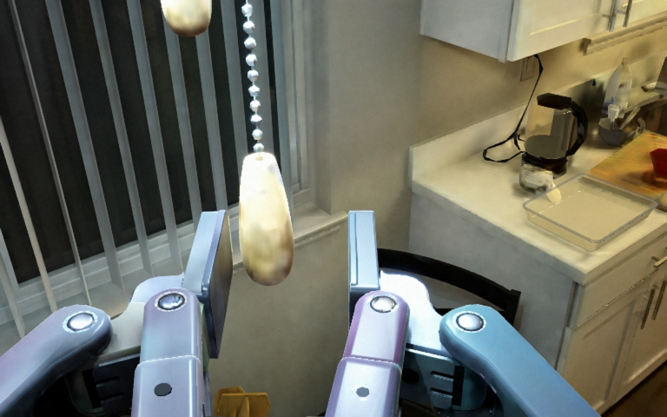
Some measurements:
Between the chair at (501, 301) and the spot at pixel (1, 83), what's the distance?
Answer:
Approximately 126.4cm.
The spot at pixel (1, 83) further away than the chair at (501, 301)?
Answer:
No.
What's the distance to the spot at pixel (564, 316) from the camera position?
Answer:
Approximately 184.1cm.
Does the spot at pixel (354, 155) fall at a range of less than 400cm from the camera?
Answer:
Yes.
